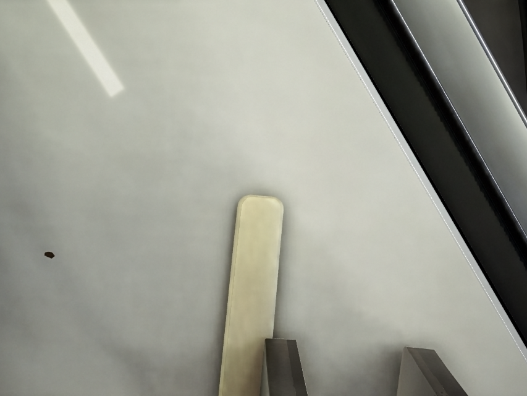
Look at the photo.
[request] Starting from the current fingertip position, how should the arm move in the gripper frame to reach pixel <123, 289>?
[reply] Left 0.051 metres; up 0.021 metres; forward 0.006 metres
[request] How much do the fingers need to go left or right to get in line with pixel <429, 318>?
[reply] Right 0.021 metres
[request] Vertically, in the gripper's view, how far is pixel <487, 62> from the jaws' center line?
[reply] Up 0.073 metres
[request] gripper has to go right for pixel <487, 62>?
[reply] Yes
[request] Forward gap along the approach axis between gripper tips and pixel <487, 62>?
[reply] Approximately 0.058 metres
